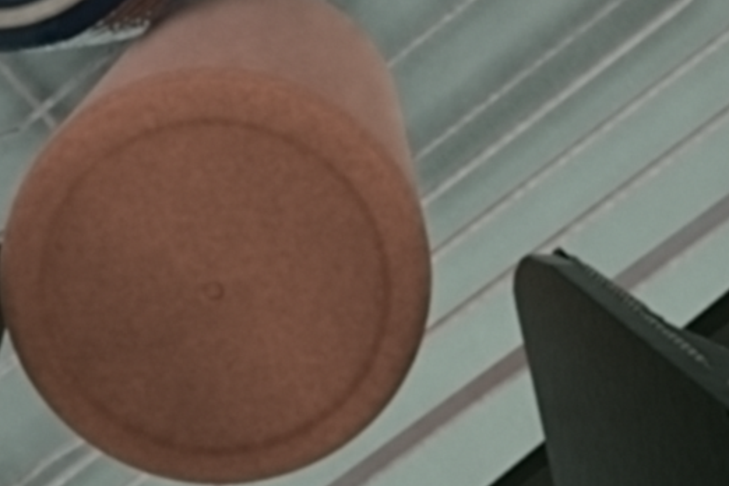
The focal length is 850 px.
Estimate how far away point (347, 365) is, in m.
0.13
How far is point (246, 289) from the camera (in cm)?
12.6
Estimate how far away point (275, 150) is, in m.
0.12
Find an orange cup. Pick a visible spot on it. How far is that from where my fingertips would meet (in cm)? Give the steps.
Where the fingertips would meet: at (261, 228), depth ≈ 14.1 cm
Orange cup: at (256, 321), depth ≈ 12.7 cm
Ahead = object depth - fingertip depth = 12.7 - 14.1 = -1.4 cm
Right of the fingertips ≈ -0.1 cm
Down from the fingertips ≈ 1.2 cm
Distance = √(ahead² + right² + down²) = √((-1.4)² + (-0.1)² + 1.2²) = 1.8 cm
